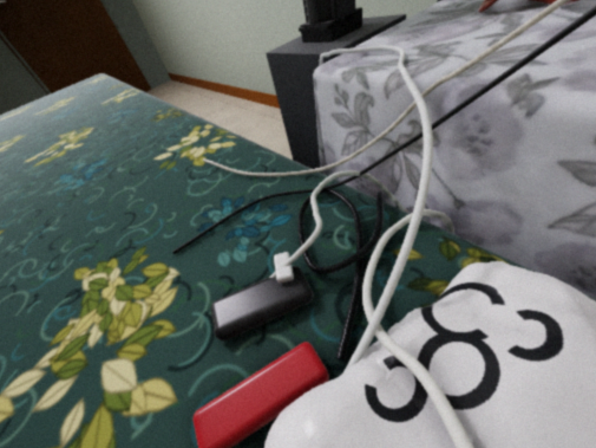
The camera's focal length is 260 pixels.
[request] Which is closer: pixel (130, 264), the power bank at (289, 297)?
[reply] the power bank at (289, 297)
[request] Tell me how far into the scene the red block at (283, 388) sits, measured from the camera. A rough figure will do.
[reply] 12 centimeters
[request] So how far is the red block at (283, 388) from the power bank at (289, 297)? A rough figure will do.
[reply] 5 centimeters
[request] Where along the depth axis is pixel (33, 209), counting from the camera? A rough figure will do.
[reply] 36 centimeters
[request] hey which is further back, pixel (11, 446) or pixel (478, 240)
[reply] pixel (478, 240)
